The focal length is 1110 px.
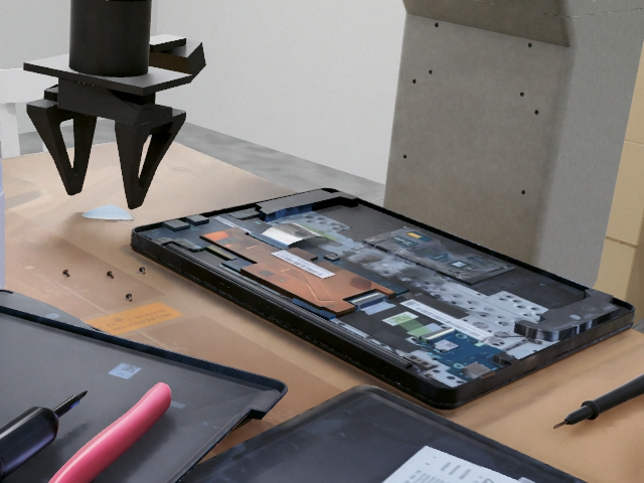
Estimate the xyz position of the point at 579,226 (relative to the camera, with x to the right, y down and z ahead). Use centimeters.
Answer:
(25.2, -1.4, 108.5)

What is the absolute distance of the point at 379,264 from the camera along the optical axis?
2.524 feet

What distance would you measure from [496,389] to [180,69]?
15.44 inches

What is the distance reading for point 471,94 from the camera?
1.04 meters

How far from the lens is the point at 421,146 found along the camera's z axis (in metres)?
1.09

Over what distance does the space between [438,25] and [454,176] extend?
14.5 cm

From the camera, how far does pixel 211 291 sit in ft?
2.37

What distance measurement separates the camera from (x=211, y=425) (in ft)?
1.75

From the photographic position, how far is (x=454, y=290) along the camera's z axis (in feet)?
2.42

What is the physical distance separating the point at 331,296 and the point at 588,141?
444mm

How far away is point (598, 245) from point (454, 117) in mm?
215

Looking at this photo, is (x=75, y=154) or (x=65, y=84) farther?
(x=75, y=154)

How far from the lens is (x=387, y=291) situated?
2.342 feet

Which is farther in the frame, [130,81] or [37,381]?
[130,81]

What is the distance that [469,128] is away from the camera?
104.8cm

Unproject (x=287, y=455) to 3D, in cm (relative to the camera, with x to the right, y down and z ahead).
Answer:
(-1.7, 10.5, 54.1)

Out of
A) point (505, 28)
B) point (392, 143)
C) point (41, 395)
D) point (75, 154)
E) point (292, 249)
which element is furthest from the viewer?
point (392, 143)
